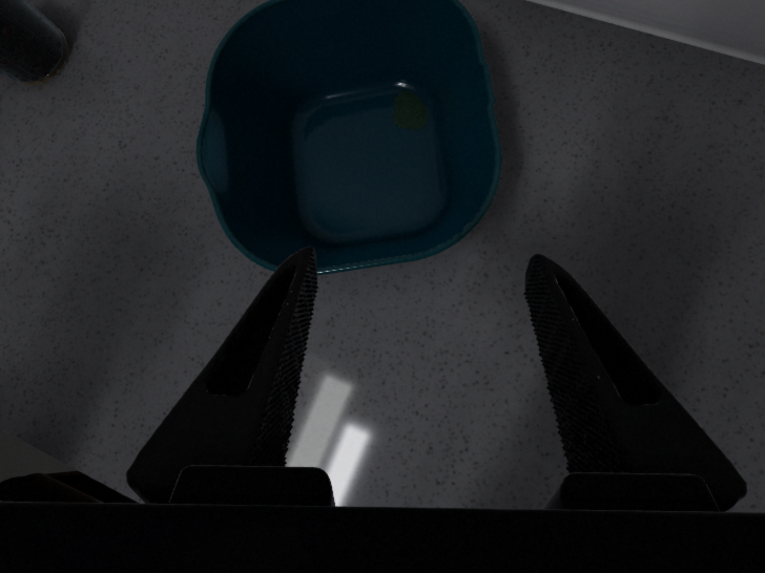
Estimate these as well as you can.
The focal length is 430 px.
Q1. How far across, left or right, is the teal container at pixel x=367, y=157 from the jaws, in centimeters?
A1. 3.9 cm to the left.

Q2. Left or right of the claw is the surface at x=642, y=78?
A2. My answer: right.

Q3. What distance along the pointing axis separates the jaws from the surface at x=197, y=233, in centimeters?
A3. Approximately 23.1 cm.

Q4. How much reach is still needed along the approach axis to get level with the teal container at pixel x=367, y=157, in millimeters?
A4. 270 mm in the pointing direction.

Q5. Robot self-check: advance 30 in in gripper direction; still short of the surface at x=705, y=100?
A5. no

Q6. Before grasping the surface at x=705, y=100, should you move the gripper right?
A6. yes

